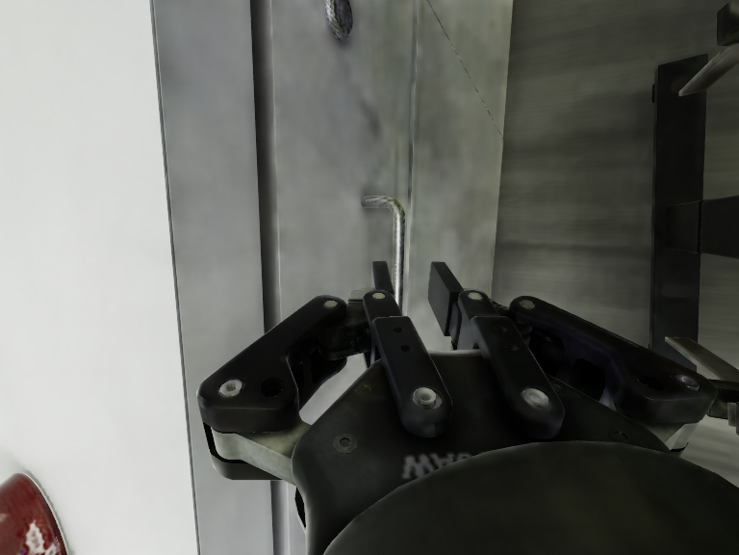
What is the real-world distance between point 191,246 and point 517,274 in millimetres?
861

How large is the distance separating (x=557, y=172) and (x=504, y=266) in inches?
9.87

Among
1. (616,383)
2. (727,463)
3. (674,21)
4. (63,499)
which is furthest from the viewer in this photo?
(727,463)

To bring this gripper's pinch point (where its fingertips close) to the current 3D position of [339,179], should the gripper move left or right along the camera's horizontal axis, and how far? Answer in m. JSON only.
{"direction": "left", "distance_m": 0.037}

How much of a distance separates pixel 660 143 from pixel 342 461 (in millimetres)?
834

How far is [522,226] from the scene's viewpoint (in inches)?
32.81

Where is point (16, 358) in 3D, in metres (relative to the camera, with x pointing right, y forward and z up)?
(-0.214, 0.200, -0.049)

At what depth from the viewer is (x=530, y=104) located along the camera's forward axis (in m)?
0.788

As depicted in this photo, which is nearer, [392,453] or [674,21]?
[392,453]

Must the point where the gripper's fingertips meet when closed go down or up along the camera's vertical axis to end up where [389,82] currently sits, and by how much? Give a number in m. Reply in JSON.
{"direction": "up", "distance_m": 0.141}

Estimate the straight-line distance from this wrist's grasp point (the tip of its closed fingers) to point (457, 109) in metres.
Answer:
0.306

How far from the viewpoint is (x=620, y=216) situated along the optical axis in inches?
29.03

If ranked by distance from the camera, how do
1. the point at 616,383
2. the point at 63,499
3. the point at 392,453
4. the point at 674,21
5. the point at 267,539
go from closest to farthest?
1. the point at 392,453
2. the point at 616,383
3. the point at 267,539
4. the point at 63,499
5. the point at 674,21

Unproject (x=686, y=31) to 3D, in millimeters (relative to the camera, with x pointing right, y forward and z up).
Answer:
(622, 648, 482)

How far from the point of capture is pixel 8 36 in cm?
14.6

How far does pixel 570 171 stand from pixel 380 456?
88.8cm

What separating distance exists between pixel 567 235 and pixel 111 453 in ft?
2.915

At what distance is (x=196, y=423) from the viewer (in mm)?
125

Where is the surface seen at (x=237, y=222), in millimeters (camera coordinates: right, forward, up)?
(-53, 133, 22)

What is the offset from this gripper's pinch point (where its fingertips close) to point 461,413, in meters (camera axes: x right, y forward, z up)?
(0.002, -0.095, -0.032)

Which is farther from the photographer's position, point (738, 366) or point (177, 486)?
point (738, 366)

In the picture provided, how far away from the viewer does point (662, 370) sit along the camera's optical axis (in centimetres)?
9.1

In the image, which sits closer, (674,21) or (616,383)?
(616,383)

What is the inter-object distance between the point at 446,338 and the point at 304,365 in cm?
37.3

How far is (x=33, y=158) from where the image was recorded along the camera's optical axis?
0.151m

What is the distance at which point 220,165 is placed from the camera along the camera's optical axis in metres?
0.125

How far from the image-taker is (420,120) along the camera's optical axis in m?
0.292
